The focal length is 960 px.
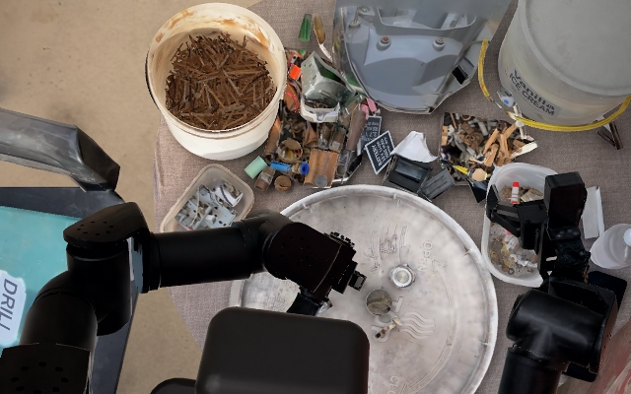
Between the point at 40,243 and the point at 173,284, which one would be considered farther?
the point at 40,243

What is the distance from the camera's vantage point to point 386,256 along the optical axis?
1615mm

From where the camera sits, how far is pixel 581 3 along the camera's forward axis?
4.950ft

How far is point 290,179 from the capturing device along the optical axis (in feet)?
5.437

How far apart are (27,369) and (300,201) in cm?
73.6

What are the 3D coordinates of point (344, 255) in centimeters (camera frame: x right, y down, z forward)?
(4.1, 8.4, 137.1)

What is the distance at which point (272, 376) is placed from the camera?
2.675ft

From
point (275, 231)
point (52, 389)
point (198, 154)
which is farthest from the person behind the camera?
point (198, 154)

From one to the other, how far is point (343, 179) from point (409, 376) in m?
0.348

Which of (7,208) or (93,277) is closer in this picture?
(93,277)

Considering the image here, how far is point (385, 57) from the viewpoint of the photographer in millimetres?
1633

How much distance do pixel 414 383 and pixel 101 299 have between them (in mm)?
610

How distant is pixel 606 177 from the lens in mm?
1687

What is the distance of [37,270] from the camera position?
5.767 feet

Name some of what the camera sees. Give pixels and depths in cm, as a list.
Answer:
- black plastic tray [412, 174]: 164.0 cm
- orange-brown block [321, 170]: 162.0 cm

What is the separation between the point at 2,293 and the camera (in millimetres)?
1751

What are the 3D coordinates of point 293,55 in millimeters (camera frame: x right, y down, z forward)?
(-38, -244, 1655)

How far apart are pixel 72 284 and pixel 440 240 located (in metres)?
0.678
